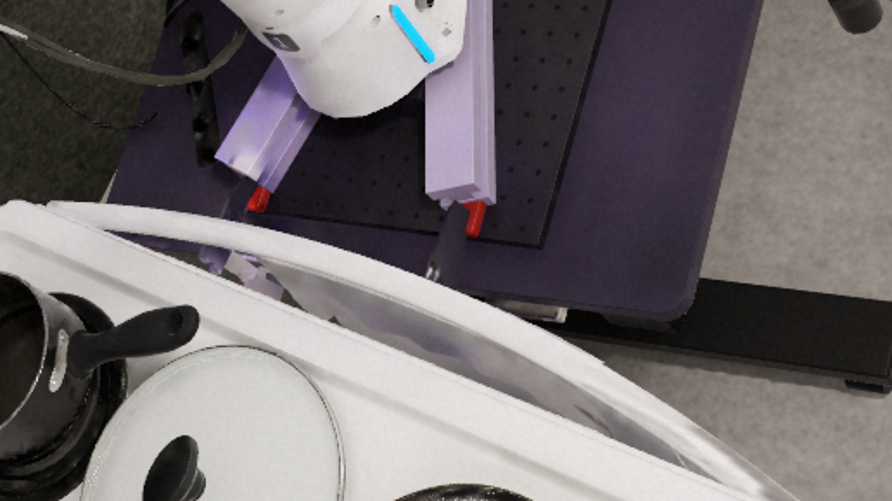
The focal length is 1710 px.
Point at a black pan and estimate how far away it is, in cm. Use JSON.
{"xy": [4, 408], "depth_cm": 138.3}
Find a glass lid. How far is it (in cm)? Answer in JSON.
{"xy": [263, 477], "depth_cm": 122.3}
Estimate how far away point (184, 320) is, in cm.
119.4
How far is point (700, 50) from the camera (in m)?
1.401
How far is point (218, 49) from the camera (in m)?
1.662
